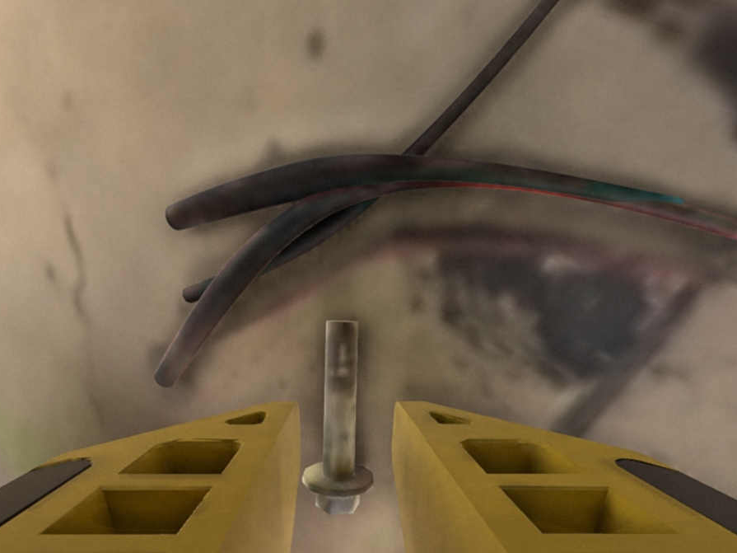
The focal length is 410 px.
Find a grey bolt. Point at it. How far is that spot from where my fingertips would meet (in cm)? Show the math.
Where the fingertips would meet: at (346, 428), depth: about 7.7 cm
Grey bolt: at (336, 492), depth: about 7.7 cm
Ahead = object depth - fingertip depth = 7.7 - 7.7 = 0.0 cm
Right of the fingertips: about -0.2 cm
Down from the fingertips: about 1.2 cm
Distance = sqrt(ahead^2 + right^2 + down^2) = sqrt(0.0^2 + (-0.2)^2 + 1.2^2) = 1.2 cm
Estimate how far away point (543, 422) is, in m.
0.075
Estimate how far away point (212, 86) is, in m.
0.092
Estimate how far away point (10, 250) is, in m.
0.125
